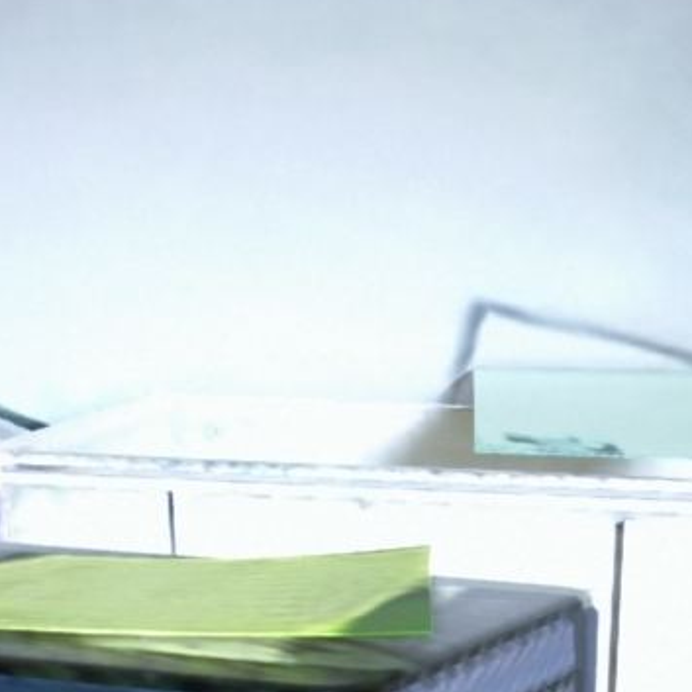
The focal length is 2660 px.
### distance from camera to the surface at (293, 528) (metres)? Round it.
1.1

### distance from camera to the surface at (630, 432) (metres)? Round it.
1.2

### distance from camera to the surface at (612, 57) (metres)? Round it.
1.5

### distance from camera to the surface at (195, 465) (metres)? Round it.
1.0

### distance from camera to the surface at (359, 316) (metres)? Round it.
1.5

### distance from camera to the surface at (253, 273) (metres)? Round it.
1.5

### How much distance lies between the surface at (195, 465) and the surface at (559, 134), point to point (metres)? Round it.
0.5

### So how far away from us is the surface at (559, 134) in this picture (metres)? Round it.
1.5

